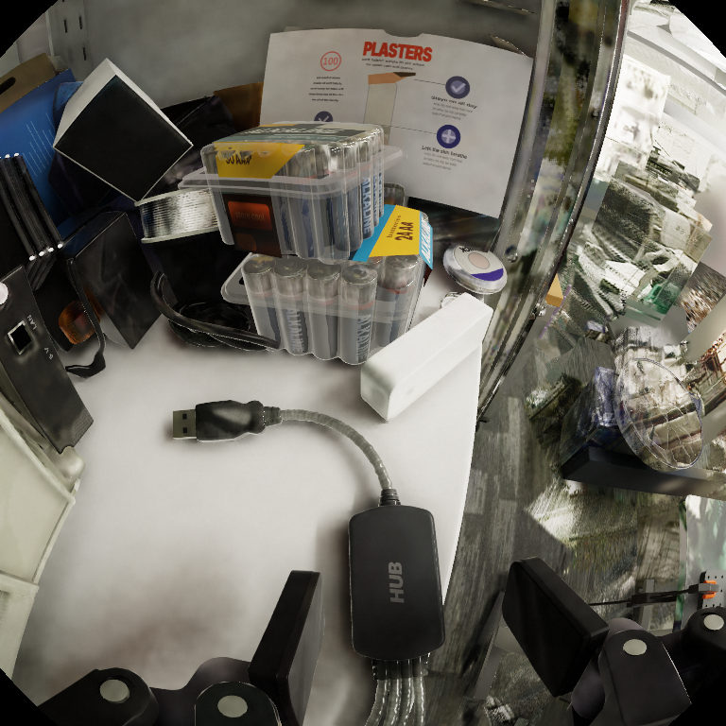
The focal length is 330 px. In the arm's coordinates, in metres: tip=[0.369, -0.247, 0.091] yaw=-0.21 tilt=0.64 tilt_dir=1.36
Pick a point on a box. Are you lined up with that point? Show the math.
Box: pixel (103, 139)
Where the gripper would land if it went straight down: (409, 589)
Offset right in the image ≈ -0.135 m
Offset up in the image ≈ 0.139 m
Image right, in the arm's axes = (cos(yaw), sin(yaw)) = (cos(-0.21), sin(-0.21)) = (0.978, -0.208)
Image up, in the arm's axes = (-sin(yaw), cos(yaw)) = (0.208, 0.978)
Move = offset right × image right + offset up × image up = -0.135 × (0.978, -0.208) + 0.139 × (0.208, 0.978) = (-0.103, 0.164) m
New position = tip + move = (0.369, -0.247) + (-0.103, 0.164) = (0.266, -0.083) m
Distance to move = √((-0.103)² + 0.164²) = 0.194 m
Lined up (within 0.02 m)? 0.194 ≥ 0.02, so no
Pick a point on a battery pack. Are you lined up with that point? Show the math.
Battery pack: pixel (254, 191)
Where the gripper would land if it went straight down: (409, 589)
Offset right in the image ≈ -0.051 m
Offset up in the image ≈ 0.104 m
Image right, in the arm's axes = (cos(yaw), sin(yaw)) = (cos(-0.21), sin(-0.21)) = (0.978, -0.208)
Image up, in the arm's axes = (-sin(yaw), cos(yaw)) = (0.208, 0.978)
Move = offset right × image right + offset up × image up = -0.051 × (0.978, -0.208) + 0.104 × (0.208, 0.978) = (-0.028, 0.112) m
New position = tip + move = (0.369, -0.247) + (-0.028, 0.112) = (0.341, -0.135) m
Distance to move = √((-0.028)² + 0.112²) = 0.115 m
Lined up (within 0.02 m)? 0.115 ≥ 0.02, so no
